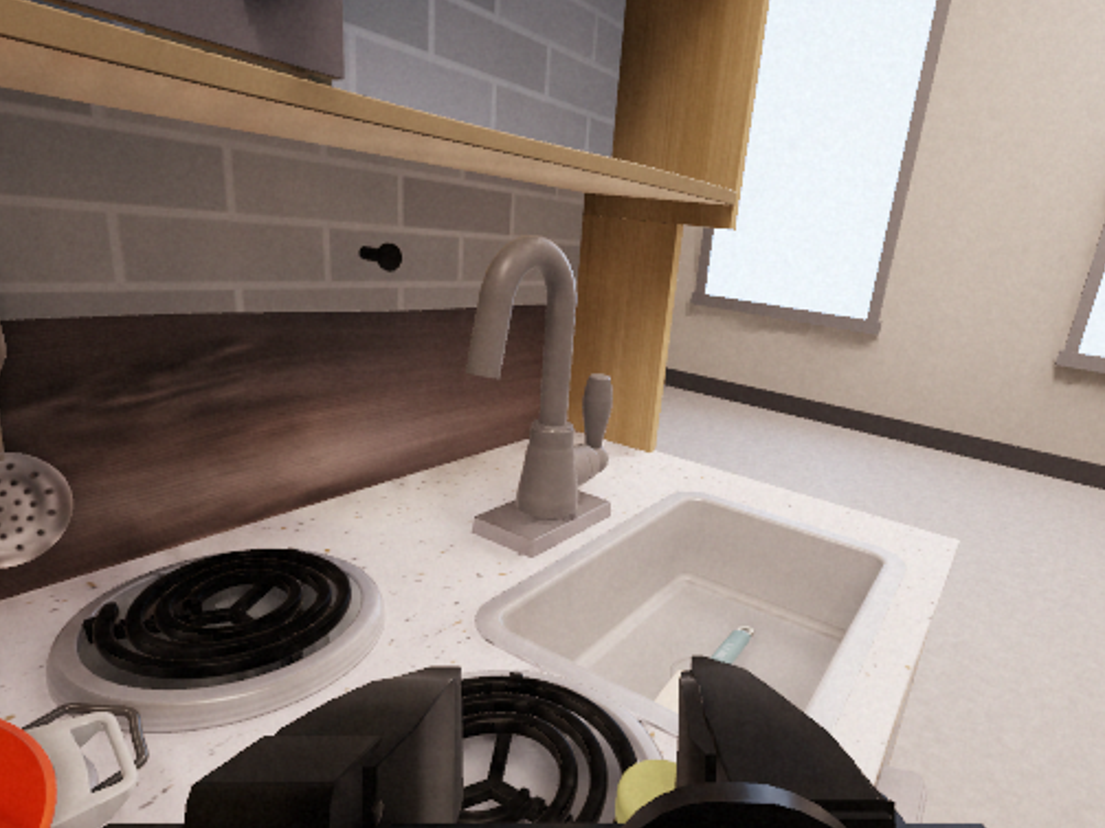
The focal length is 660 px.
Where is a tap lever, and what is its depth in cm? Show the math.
Position in the image: (598, 420)
Edges: (597, 373), (597, 447)
Apparent size = 447 - 373 = 74 px
Actual size ~ 5.5 cm
Distance from the camera = focal length * actual size / apparent size = 660 * 5.5 / 74 = 49.1 cm
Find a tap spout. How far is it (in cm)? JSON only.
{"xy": [559, 374], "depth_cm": 42.3}
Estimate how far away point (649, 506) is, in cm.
51.8
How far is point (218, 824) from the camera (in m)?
0.064
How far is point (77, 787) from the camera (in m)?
0.174
